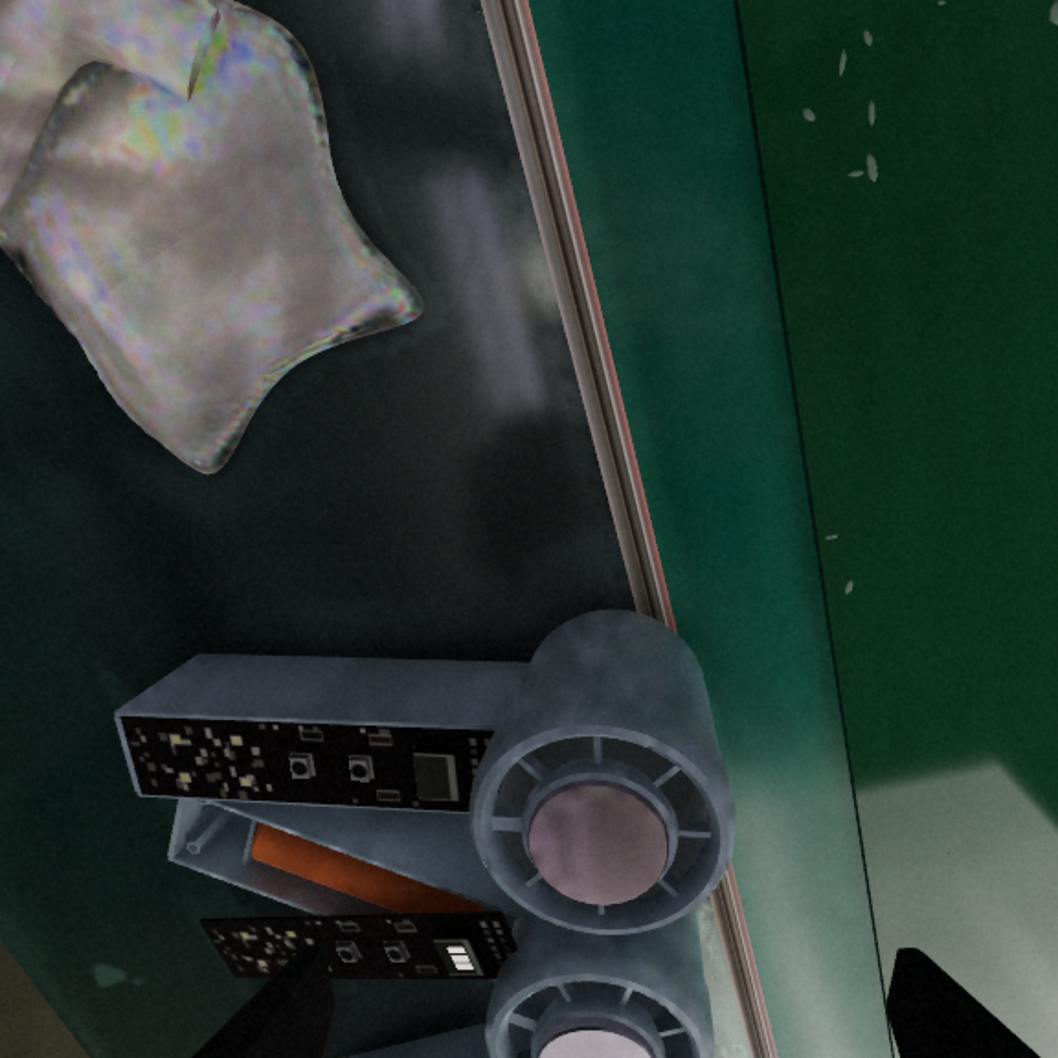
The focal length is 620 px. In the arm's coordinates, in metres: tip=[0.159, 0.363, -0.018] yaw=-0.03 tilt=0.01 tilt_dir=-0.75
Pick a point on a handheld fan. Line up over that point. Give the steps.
Handheld fan: pixel (585, 730)
Going straight down, the gripper lands at: (605, 830)
Error right in the picture ≈ -0.005 m
Error up in the picture ≈ 0.022 m
Picture right, in the arm's axes = (cos(yaw), sin(yaw)) = (cos(-0.03), sin(-0.03)) = (1.000, -0.030)
Picture up, in the arm's axes = (-sin(yaw), cos(yaw)) = (0.030, 1.000)
Move = error right × picture right + error up × picture up = -0.005 × (1.000, -0.030) + 0.022 × (0.030, 1.000) = (-0.004, 0.022) m
Target = tip + move = (0.159, 0.363) + (-0.004, 0.022) = (0.155, 0.385) m
Distance to move = √((-0.004)² + 0.022²) = 0.022 m
Lined up to begin with (within 0.02 m)? 0.022 ≥ 0.02, so no
